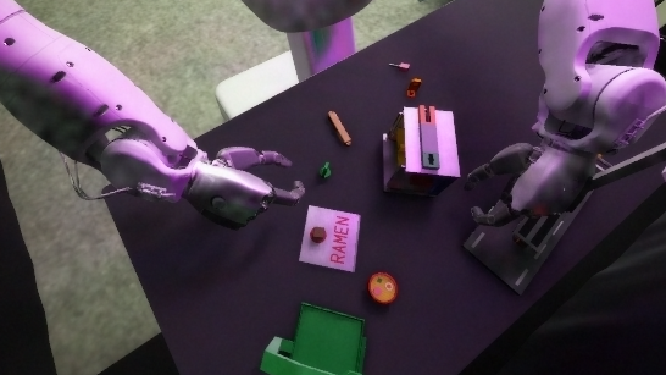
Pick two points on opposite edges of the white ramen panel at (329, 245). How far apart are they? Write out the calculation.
Actual span ≈ 10.4 cm
Edges: (326, 267), (336, 210)
Apparent span = √((336 - 326)² + (267 - 210)²) = 58 px
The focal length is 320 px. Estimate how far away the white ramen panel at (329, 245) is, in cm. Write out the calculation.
Distance = focal length × actual span / apparent span = 320 × 10.4 / 58 = 57.4 cm
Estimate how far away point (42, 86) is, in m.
0.323
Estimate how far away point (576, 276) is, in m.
1.265
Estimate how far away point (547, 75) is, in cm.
42.5
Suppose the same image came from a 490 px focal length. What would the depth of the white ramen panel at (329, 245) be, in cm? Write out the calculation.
Distance = focal length × actual span / apparent span = 490 × 10.4 / 58 = 87.9 cm
